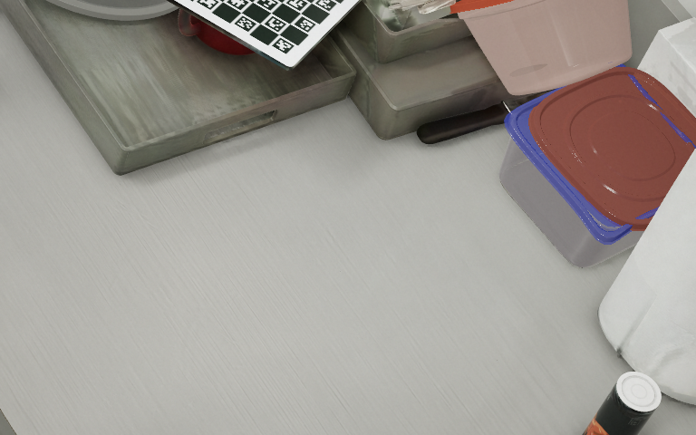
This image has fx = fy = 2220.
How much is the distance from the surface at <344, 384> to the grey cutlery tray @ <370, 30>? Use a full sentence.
In the real scene, the surface at <344, 384> and the grey cutlery tray @ <370, 30> are separated by 0.37 m, point to point.
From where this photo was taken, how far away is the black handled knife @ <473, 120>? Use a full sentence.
Measured from the camera, the black handled knife @ <473, 120> is 2.13 m away.
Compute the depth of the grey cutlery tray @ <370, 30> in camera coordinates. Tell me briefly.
The grey cutlery tray @ <370, 30> sits 2.08 m from the camera.
